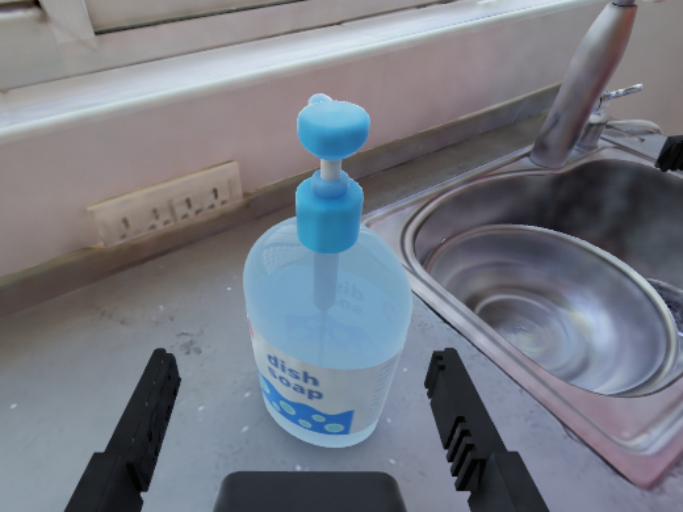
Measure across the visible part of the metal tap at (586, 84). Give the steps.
Real span ≈ 5.6 cm
Edge pixels: (566, 74), (602, 92)
Span in the image = √((602 − 566)² + (92 − 74)²) = 40 px
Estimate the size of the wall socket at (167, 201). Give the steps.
Real span ≈ 18.2 cm
Edge pixels: (94, 226), (240, 178)
Span in the image = √((240 − 94)² + (226 − 178)²) = 154 px
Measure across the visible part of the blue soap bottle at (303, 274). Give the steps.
Real span ≈ 9.5 cm
Edge pixels: (243, 286), (397, 258)
Span in the image = √((397 − 243)² + (286 − 258)²) = 157 px
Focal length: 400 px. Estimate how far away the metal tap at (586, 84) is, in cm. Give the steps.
Distance = focal length × real span ÷ span in the image = 400 × 5.6 ÷ 40 = 56.0 cm
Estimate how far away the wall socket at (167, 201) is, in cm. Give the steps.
Distance = focal length × real span ÷ span in the image = 400 × 18.2 ÷ 154 = 47.3 cm
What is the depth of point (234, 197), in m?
0.535
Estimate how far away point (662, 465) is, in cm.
33.7
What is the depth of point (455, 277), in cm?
69.1
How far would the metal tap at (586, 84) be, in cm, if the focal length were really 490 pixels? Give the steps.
Distance = focal length × real span ÷ span in the image = 490 × 5.6 ÷ 40 = 68.6 cm
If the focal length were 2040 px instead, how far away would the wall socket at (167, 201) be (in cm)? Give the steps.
Distance = focal length × real span ÷ span in the image = 2040 × 18.2 ÷ 154 = 241.1 cm
